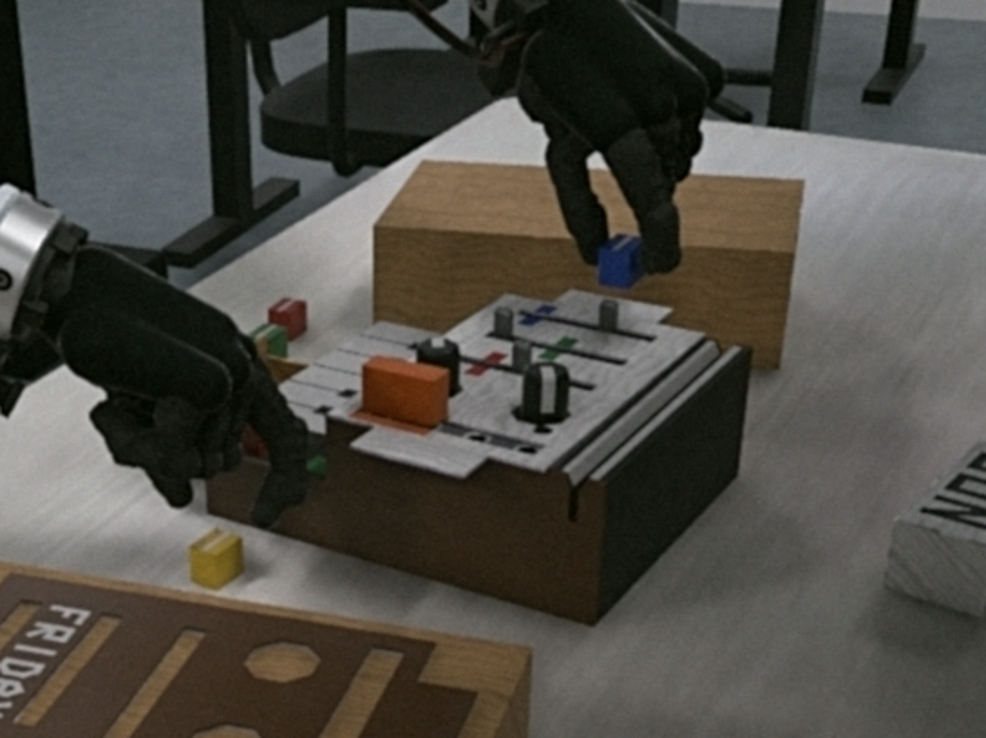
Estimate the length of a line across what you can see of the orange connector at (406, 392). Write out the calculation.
Real size ~ 4.5 cm
Opposite edges: (361, 383), (448, 401)
Size in the image = sqrt((448 - 361)**2 + (401 - 383)**2) = 89 px
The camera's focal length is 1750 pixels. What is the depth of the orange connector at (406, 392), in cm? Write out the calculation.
Distance = focal length * real size / size in the image = 1750 * 4.5 / 89 = 88.5 cm
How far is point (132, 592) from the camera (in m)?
0.751
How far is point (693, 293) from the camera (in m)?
1.111
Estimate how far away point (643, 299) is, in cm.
112.3
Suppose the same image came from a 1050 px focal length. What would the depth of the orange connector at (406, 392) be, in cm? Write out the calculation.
Distance = focal length * real size / size in the image = 1050 * 4.5 / 89 = 53.1 cm
